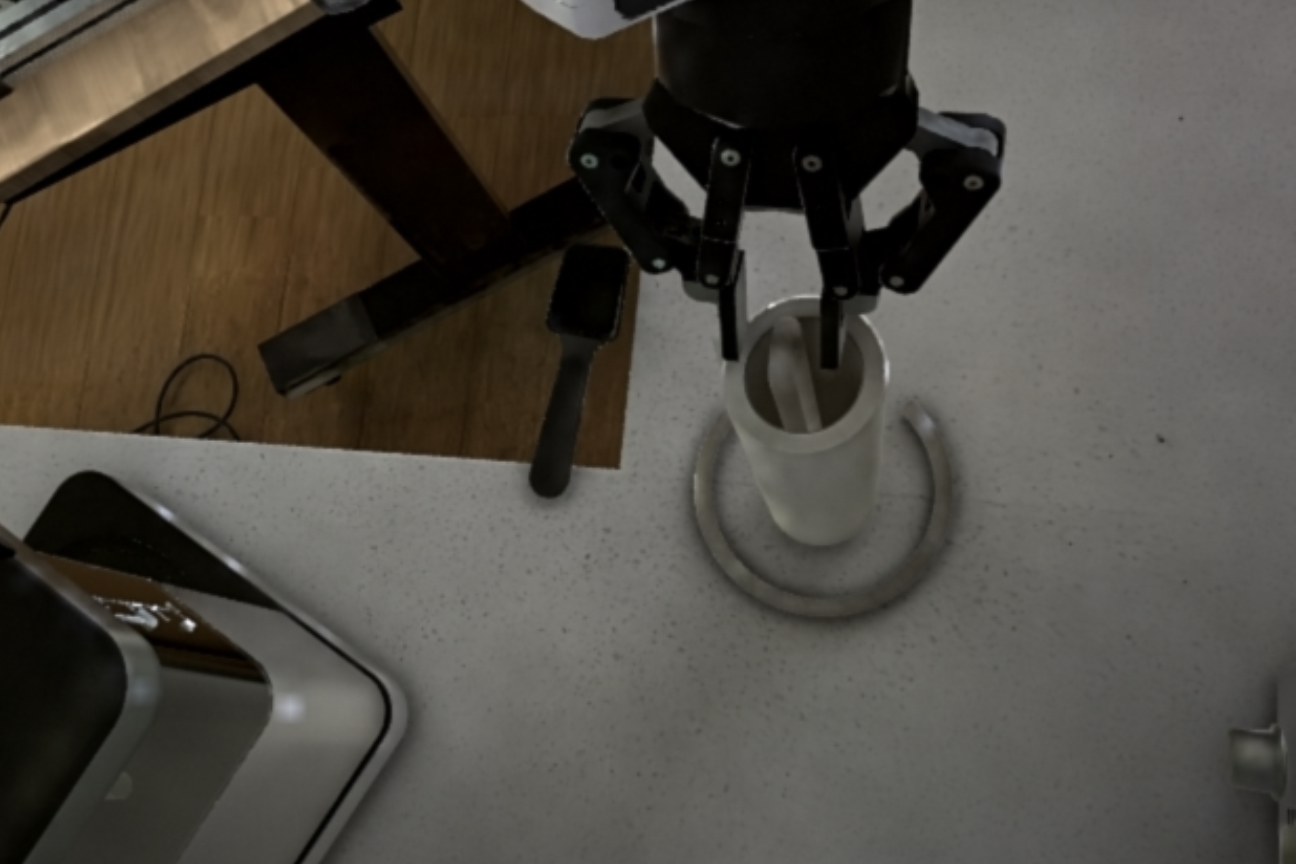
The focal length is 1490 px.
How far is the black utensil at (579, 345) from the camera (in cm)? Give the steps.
Physical size ≈ 14.9 cm
Edges: (555, 496), (596, 243)
Apparent size = √((596 - 555)² + (496 - 243)²) = 256 px
Distance = focal length · physical size / apparent size = 1490 · 14.9 / 256 = 86.7 cm
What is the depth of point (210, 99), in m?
1.184
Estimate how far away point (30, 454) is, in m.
0.968
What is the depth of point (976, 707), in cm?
78.2
